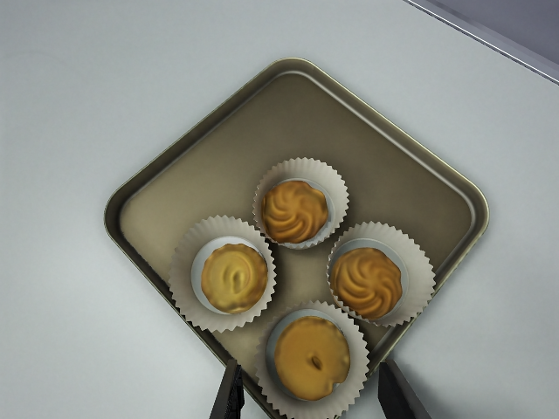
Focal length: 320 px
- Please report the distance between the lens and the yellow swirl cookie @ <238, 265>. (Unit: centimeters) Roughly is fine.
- 19 centimeters.
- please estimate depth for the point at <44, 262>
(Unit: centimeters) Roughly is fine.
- 21 centimeters.
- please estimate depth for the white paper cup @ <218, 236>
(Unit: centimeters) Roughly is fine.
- 21 centimeters.
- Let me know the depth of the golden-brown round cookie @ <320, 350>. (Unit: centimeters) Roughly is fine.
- 18 centimeters.
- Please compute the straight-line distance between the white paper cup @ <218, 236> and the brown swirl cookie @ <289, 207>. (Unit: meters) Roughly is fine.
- 0.05 meters.
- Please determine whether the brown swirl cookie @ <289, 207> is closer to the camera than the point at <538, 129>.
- Yes.
